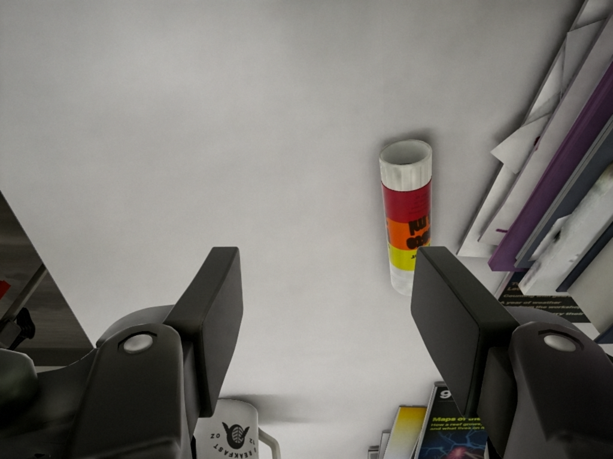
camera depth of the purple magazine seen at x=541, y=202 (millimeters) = 209
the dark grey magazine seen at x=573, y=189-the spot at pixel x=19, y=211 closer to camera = dark grey magazine seen at x=573, y=189
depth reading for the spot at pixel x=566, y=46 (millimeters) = 165
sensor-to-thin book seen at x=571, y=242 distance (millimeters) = 211
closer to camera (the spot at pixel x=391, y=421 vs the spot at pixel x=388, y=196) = spot at pixel x=388, y=196
